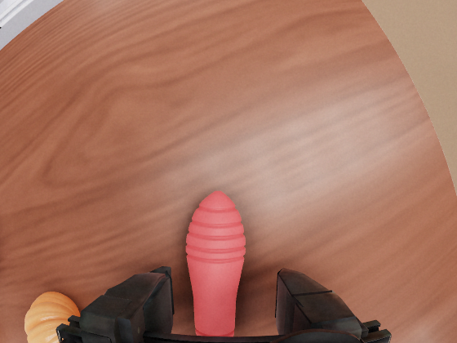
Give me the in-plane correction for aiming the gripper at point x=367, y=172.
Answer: right 0.071 meters; up 0.054 meters
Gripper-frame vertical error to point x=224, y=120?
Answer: up 0.078 meters
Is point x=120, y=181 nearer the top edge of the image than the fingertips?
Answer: yes
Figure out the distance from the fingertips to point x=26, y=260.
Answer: 0.124 meters
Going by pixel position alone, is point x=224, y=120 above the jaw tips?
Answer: yes
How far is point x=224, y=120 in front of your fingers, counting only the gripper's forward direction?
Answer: 0.013 meters
